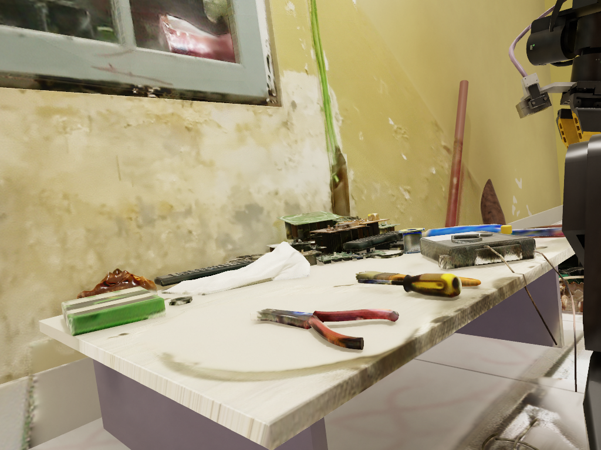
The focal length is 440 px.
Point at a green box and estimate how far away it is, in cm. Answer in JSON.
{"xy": [115, 303], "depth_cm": 59.0}
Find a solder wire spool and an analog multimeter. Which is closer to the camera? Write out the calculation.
Solder wire spool: at (409, 243), depth: about 85.3 cm
Analog multimeter: at (449, 255), depth: about 65.6 cm
Depths: 65.6 < 85.3
Answer: analog multimeter
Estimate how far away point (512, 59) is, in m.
0.710
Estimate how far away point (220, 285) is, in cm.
72.4
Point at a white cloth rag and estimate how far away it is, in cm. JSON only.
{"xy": [273, 262], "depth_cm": 78.1}
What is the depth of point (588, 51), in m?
0.659
